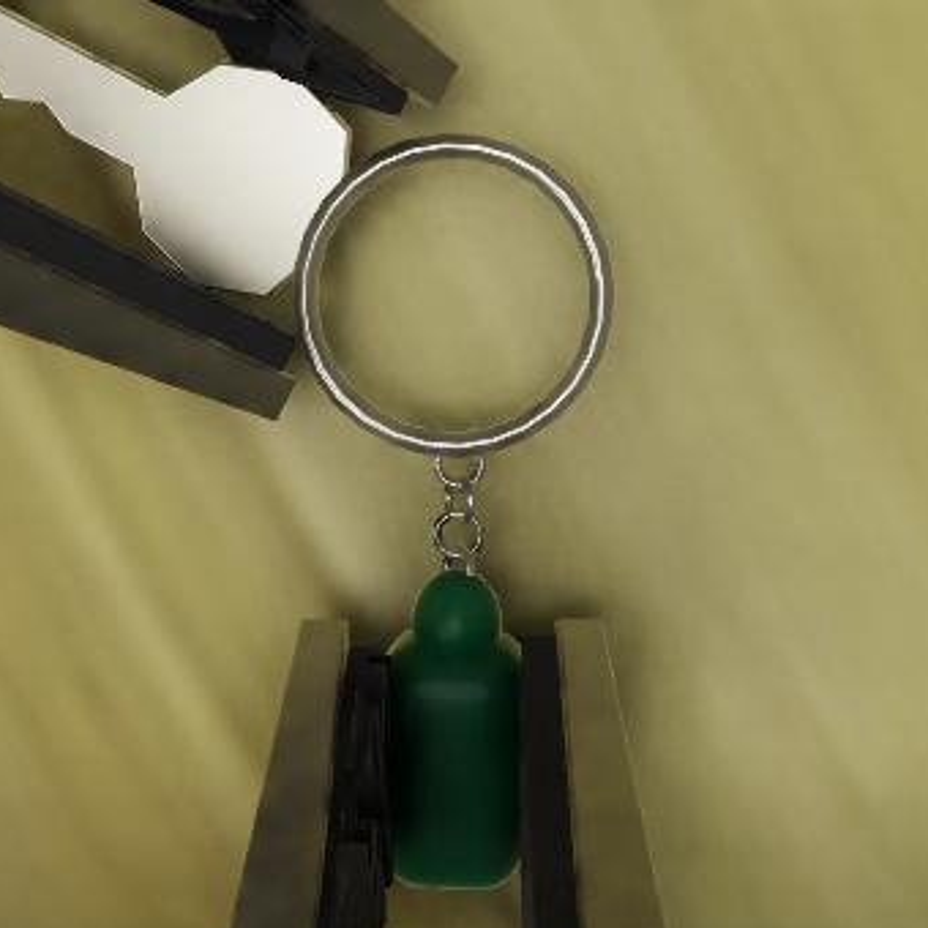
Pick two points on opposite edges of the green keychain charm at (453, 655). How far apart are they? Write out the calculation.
Real size ≈ 3.6 cm
Edges: (450, 889), (457, 472)
Size in pixels = √((457 - 450)² + (889 - 472)²) = 417 px
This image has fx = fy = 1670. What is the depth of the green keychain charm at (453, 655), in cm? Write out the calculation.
Depth = focal length · real size / size in pixels = 1670 · 3.6 / 417 = 14.4 cm
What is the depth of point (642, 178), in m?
0.152
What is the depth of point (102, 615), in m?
0.155
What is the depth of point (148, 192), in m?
0.141
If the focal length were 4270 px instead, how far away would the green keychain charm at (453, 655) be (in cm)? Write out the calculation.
Depth = focal length · real size / size in pixels = 4270 · 3.6 / 417 = 36.9 cm
